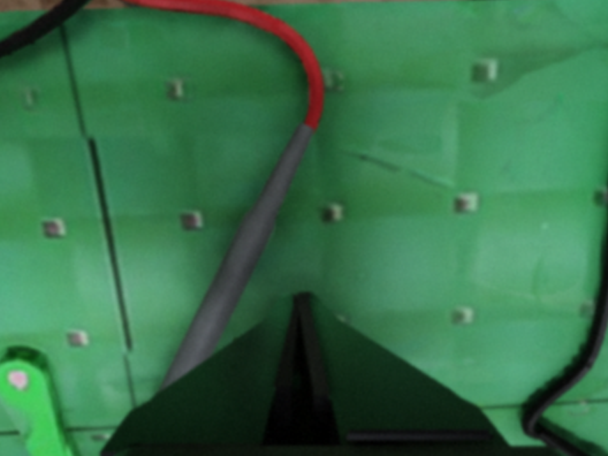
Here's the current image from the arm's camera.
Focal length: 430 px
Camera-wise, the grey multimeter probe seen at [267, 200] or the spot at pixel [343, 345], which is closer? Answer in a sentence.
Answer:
The nearer one is the spot at pixel [343, 345].
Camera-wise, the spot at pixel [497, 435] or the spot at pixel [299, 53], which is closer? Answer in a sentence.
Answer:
The nearer one is the spot at pixel [497, 435].
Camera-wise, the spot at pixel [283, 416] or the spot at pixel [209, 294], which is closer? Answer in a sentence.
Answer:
The nearer one is the spot at pixel [283, 416].
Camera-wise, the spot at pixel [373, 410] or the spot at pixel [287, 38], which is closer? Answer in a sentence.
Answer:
The nearer one is the spot at pixel [373, 410].
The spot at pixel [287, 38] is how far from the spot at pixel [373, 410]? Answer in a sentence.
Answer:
I'd say 93 mm.
